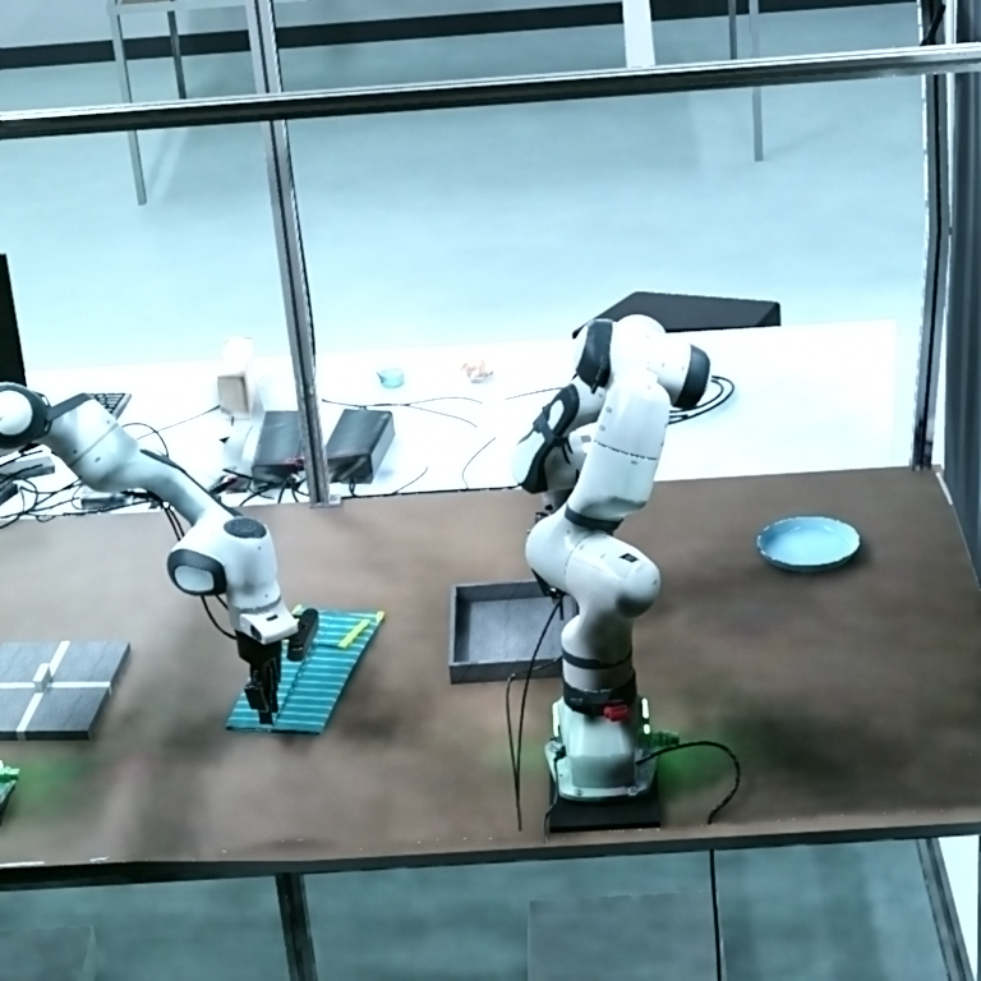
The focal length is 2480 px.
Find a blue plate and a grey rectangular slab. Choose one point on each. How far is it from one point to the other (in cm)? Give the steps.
Blue plate: at (797, 540), depth ~ 462.7 cm
Grey rectangular slab: at (64, 703), depth ~ 428.1 cm
Difference in the image plane ~ 133.5 cm
Depth difference = 462.7 - 428.1 = 34.6 cm
Distance = sqrt(difference in the image plane**2 + depth difference**2) = sqrt(133.5**2 + 34.6**2) = 137.9 cm
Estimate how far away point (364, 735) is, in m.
4.150
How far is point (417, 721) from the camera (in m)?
4.176
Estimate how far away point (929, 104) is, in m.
4.510
